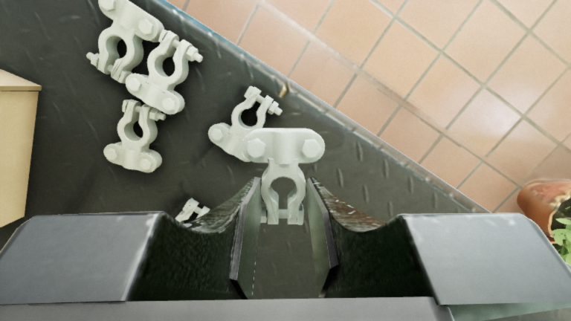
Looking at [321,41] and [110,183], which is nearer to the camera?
[110,183]

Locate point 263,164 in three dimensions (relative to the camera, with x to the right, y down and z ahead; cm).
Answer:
(-2.2, 0.4, 23.5)

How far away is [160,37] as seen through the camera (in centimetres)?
19.0

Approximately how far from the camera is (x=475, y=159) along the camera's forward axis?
1.255 metres

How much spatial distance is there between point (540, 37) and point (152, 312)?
65.94 inches

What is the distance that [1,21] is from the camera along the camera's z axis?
200 millimetres

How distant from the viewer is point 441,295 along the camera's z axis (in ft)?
0.094

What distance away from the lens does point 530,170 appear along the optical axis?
1.269 metres

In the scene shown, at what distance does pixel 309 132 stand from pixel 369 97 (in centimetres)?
114.4

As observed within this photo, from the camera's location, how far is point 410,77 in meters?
1.137

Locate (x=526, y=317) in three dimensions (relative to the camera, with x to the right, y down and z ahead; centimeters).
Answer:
(29.3, 19.1, 29.0)

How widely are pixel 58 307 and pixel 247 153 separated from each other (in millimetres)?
111

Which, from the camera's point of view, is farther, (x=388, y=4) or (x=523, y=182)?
(x=523, y=182)

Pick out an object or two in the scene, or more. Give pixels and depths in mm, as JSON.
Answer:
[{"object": "battery terminal clamp", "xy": [129, 28], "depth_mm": 186}]

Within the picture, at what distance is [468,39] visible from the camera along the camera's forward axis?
108.5 centimetres

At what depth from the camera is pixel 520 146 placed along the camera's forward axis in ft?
4.040

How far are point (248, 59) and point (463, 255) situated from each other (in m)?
0.210

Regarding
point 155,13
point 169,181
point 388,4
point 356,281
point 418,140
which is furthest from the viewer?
point 418,140
